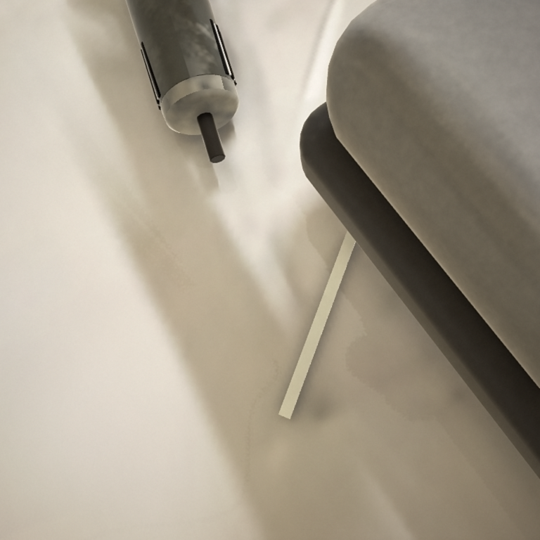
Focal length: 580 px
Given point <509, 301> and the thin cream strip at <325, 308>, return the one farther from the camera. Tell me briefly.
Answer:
That would be the thin cream strip at <325, 308>.
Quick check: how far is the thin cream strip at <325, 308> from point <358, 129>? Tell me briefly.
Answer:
That's roughly 166 millimeters.
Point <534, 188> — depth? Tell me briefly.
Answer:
About 217 millimeters from the camera.
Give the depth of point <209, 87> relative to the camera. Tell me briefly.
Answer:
It's roughly 394 millimeters from the lens.
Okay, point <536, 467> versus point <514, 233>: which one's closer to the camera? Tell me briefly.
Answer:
That would be point <514, 233>.
